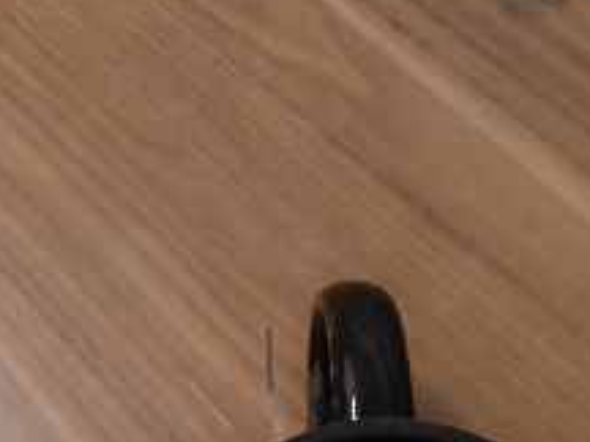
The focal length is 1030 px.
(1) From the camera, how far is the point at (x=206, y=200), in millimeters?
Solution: 346 mm
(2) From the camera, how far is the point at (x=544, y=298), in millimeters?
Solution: 338 mm
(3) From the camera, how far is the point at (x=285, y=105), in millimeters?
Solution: 365 mm
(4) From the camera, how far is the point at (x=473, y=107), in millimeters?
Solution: 370 mm
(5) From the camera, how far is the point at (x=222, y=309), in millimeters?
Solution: 329 mm
